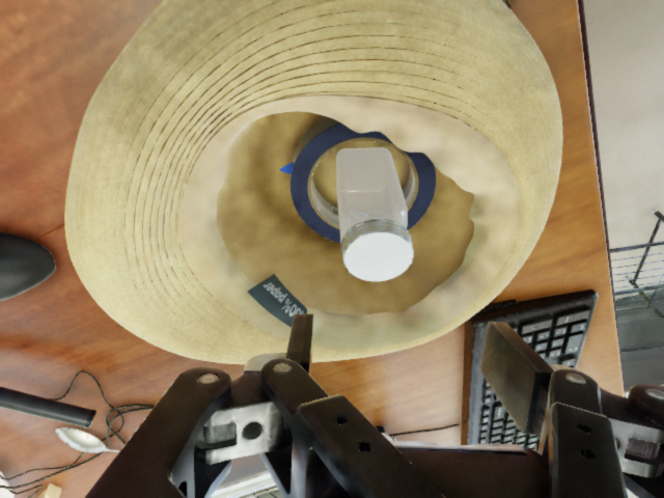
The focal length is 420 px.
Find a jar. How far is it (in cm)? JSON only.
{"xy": [374, 173], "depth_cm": 29.3}
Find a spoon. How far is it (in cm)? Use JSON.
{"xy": [85, 445], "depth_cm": 55.6}
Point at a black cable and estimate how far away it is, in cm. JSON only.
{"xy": [140, 409], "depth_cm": 52.3}
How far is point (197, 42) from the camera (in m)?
0.168
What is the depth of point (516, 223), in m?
0.281
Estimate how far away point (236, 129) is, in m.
0.217
